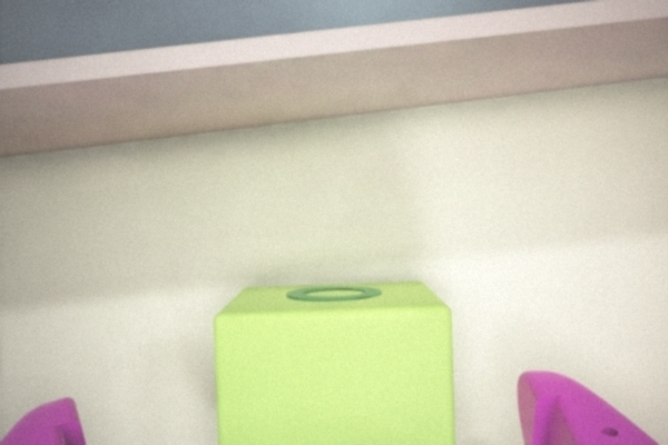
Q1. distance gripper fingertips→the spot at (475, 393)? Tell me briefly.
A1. Estimated at 1.4 in.

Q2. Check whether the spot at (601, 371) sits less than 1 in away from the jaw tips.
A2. No.

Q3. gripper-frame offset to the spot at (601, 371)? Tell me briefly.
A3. Shift 1.4 in right, 0.7 in down and 1.1 in forward.

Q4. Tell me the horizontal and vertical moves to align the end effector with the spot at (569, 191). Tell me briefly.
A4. Correction is 1.2 in right and 0.4 in up.

